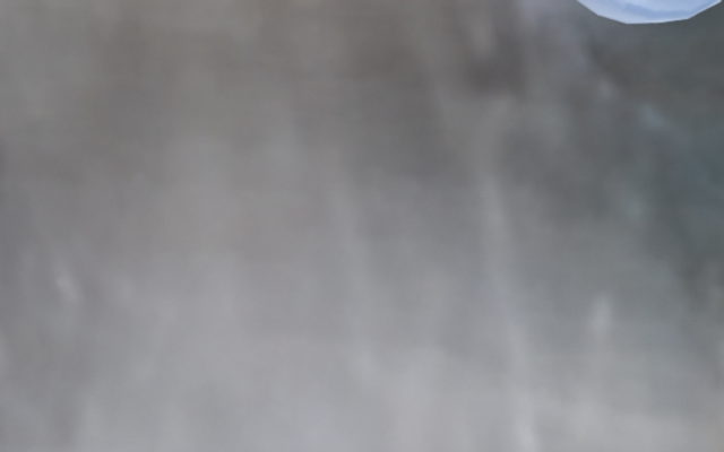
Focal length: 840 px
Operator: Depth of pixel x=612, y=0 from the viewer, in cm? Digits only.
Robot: 9.0
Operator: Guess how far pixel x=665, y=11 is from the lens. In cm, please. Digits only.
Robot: 8.9
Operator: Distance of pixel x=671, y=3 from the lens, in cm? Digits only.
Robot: 8.9
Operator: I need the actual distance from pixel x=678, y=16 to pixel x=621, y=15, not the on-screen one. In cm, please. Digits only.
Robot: 0.6
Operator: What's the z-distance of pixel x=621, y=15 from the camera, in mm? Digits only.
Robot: 95
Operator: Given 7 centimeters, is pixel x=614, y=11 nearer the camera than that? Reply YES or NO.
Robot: NO.
